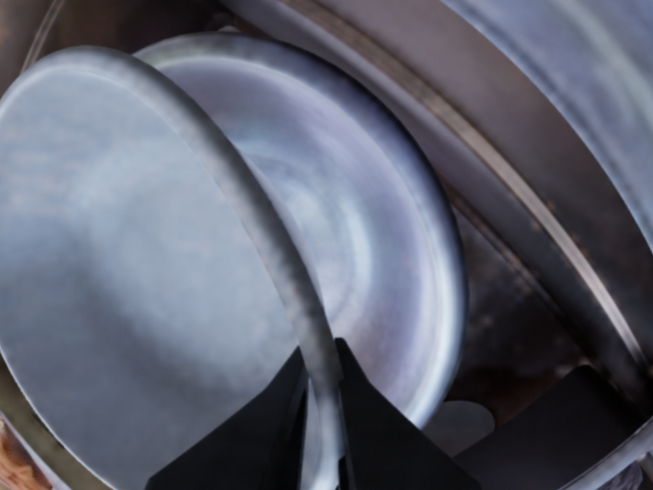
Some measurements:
Input: Could you tell me how far apart the point at (166, 53) and the point at (627, 345) really are? I need it in inches. Round it. Return JSON.
Output: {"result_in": 11}
Input: What depth does the camera see the point at (345, 281) at? I need it in inches. Round it. Return JSON.
Output: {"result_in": 11}
Input: Estimate the camera's range to the point at (111, 486). I need it in inches. Round it. Return JSON.
Output: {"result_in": 5}
Input: Is the point at (627, 345) farther from the camera than the point at (33, 363)? Return JSON.
Output: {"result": false}
Input: Quick sanity check: the point at (166, 53) more than 8 inches out from the camera? Return JSON.
Output: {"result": false}
